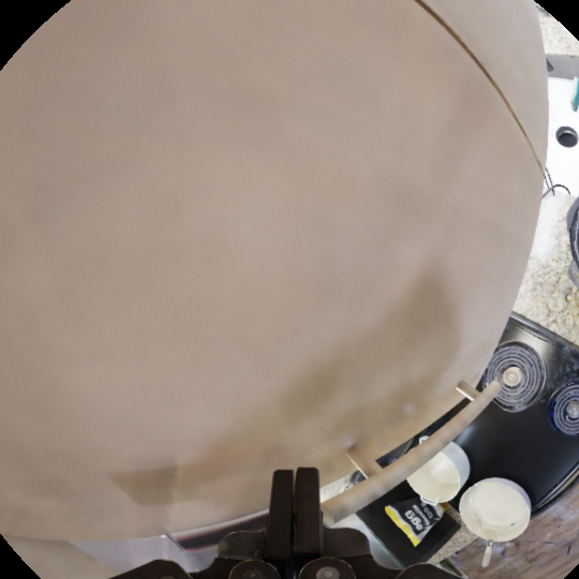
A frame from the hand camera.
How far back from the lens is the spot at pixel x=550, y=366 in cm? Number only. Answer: 43.6
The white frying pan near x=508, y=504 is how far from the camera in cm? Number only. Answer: 43.0
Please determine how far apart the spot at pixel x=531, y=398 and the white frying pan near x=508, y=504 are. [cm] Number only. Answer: 40.6
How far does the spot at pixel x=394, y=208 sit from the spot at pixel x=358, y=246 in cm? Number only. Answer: 1.7
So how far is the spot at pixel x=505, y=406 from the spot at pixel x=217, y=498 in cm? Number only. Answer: 88.0
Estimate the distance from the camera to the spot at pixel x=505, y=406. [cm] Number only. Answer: 55.4
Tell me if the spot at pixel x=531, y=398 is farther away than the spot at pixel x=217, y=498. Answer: Yes
